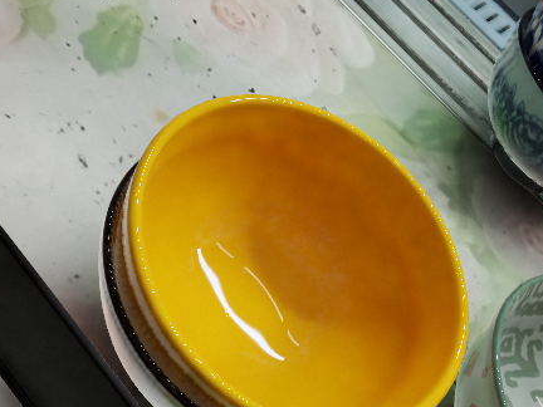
How far apart are the spot at (92, 377) and the spot at (199, 319) in real space, point to point?
A) 3 inches
B) 2 inches
C) 9 inches
D) 5 inches
A) 3 inches

Estimate the camera's range to the spot at (303, 5).
A) 17 inches
B) 9 inches
A) 17 inches

Measure how much further back the spot at (81, 126) is relative to the spot at (136, 382).
A) 2 inches
B) 4 inches
B) 4 inches

Under 21 inches from the camera, the spot at (199, 319)?
A) No
B) Yes
B) Yes

how about the spot at (92, 377), is it farther than 20 inches from the camera
A) Yes
B) No
B) No

Say the depth of the spot at (197, 173).
A) 31 inches
B) 17 inches
C) 10 inches
C) 10 inches

what depth is the spot at (185, 194) at
A) 5 inches
B) 10 inches
B) 10 inches

